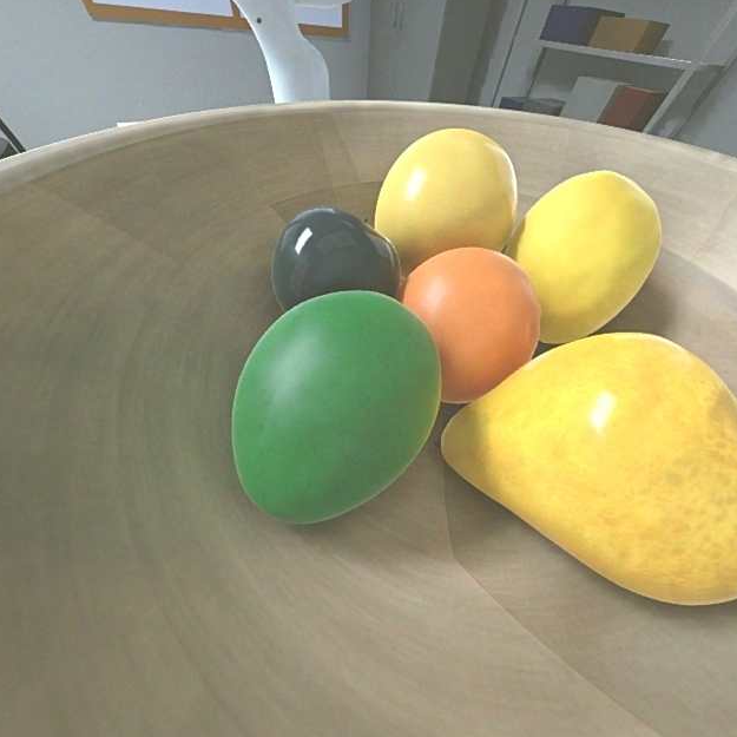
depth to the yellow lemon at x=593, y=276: 4.5 inches.
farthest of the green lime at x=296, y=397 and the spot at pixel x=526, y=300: The spot at pixel x=526, y=300.
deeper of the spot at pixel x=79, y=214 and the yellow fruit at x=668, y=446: The spot at pixel x=79, y=214.
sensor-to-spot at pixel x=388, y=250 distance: 4.6 inches.
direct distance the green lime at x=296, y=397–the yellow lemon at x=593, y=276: 5.5 inches.
